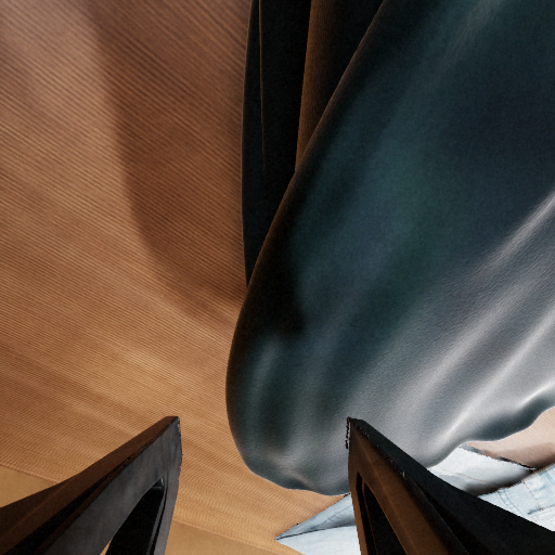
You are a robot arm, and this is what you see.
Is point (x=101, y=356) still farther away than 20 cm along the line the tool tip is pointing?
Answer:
No
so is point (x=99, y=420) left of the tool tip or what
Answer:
Yes
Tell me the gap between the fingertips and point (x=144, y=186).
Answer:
13.7 cm
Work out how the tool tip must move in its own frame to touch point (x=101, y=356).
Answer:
11.6 cm left, 4.7 cm down, 14.0 cm forward
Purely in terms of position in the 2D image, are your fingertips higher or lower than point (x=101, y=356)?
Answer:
Lower
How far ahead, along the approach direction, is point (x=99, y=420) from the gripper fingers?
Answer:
16.1 cm
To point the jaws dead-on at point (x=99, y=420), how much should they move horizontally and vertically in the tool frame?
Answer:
13.5 cm left, 11.1 cm down
